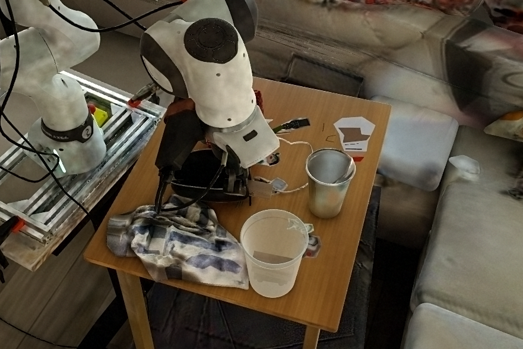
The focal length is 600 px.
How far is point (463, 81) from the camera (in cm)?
202.7
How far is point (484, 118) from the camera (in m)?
2.05
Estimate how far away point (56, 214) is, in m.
1.49
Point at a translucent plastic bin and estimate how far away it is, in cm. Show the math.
Position in the image: (285, 236)
Edge pixels: (255, 291), (284, 210)
Size in the image = sqrt((284 - 255)**2 + (291 - 210)**2) = 86 px
True size ~ 16.1 cm
Depth = focal length * true size / size in the image = 600 * 16.1 / 86 = 112.3 cm
